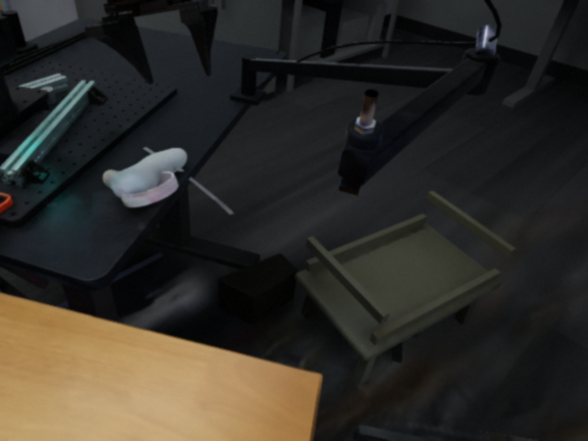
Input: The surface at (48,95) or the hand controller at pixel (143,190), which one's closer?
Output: hand controller at pixel (143,190)
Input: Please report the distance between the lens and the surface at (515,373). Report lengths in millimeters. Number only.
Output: 1339
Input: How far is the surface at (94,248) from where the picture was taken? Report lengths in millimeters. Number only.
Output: 529
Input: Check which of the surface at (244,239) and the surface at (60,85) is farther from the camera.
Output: surface at (244,239)
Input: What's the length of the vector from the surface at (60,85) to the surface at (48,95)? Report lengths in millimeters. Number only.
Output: 91
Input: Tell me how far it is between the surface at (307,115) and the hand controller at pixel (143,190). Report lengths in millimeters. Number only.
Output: 1995
